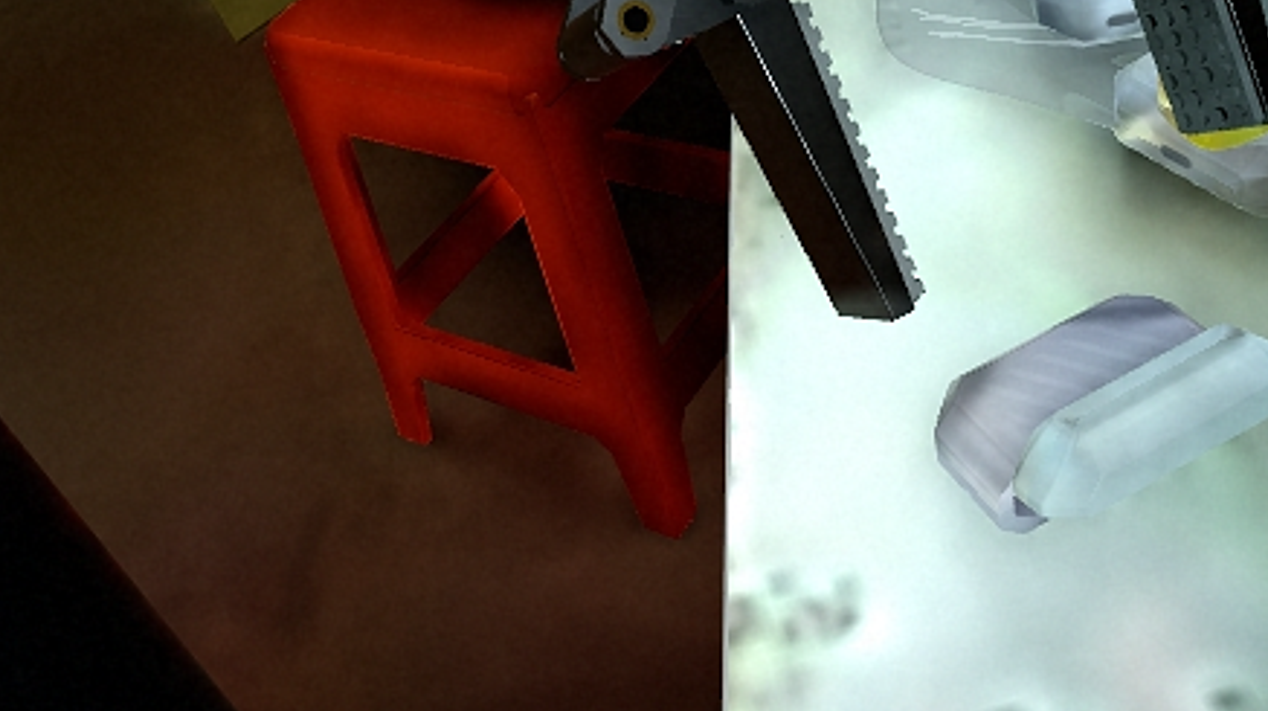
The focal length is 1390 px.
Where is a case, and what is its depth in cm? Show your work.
Pixel: (1066, 436)
Edges: (957, 482), (1241, 331)
Apparent size = √((1241 − 957)² + (482 − 331)²) = 322 px
Physical size ≈ 5.8 cm
Distance = focal length × physical size / apparent size = 1390 × 5.8 / 322 = 25.0 cm
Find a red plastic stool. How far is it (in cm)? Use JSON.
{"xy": [433, 27], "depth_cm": 103.9}
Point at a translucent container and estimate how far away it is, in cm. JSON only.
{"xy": [1141, 126], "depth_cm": 32.6}
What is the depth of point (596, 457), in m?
1.34
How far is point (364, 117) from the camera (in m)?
1.09
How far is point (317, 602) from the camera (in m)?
1.29
